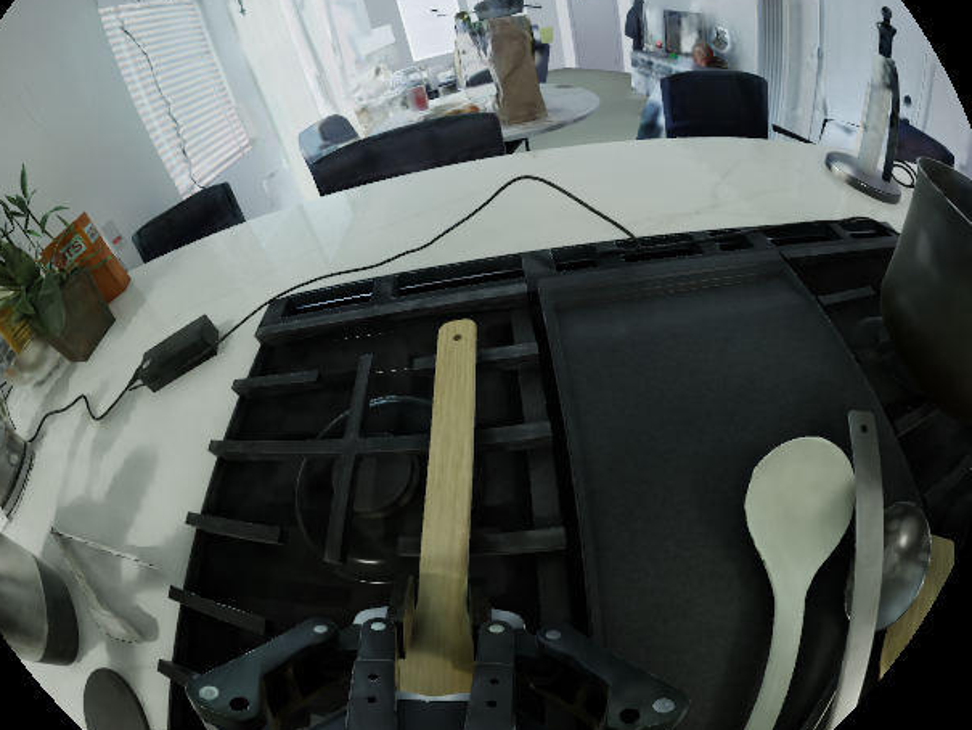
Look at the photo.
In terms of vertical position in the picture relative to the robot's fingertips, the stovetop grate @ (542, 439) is further up.
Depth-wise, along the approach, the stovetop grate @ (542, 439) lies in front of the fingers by 2.1 in.
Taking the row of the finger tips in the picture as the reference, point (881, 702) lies below it.
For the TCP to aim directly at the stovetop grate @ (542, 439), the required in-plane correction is 2.1 in to the right and 2.4 in up.
